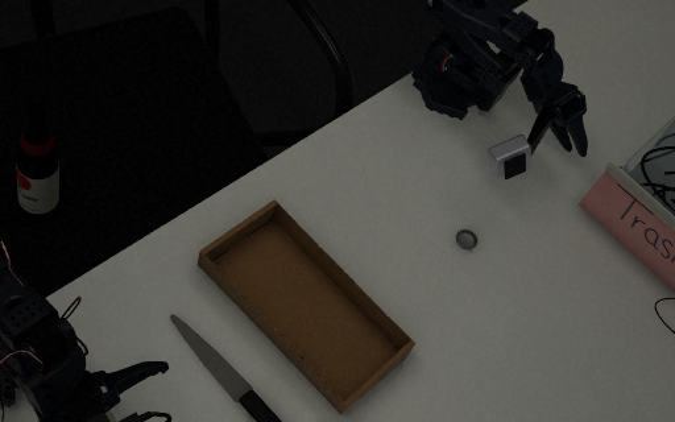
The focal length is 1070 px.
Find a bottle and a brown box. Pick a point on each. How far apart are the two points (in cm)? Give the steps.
Bottle: at (32, 183), depth ≈ 147.5 cm
Brown box: at (343, 343), depth ≈ 129.6 cm
Gap in the image plane ≈ 47.2 cm
Depth gap = 147.5 − 129.6 = 17.9 cm
Total distance = √(gap in the image plane² + depth gap²) = √(47.2² + 17.9²) = 50.5 cm
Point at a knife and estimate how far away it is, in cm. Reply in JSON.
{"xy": [211, 363], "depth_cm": 124.7}
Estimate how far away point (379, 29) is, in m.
2.564
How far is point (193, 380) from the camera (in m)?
1.235
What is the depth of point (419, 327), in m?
1.336
